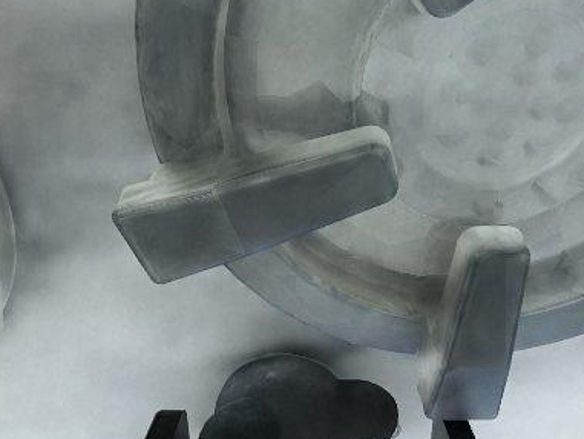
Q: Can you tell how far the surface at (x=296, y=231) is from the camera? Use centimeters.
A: 8.4
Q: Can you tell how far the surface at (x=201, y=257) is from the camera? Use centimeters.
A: 8.7
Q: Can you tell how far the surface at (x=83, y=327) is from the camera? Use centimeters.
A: 13.4
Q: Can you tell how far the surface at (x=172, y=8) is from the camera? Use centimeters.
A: 7.9
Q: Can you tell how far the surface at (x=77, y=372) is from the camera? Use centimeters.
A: 14.4
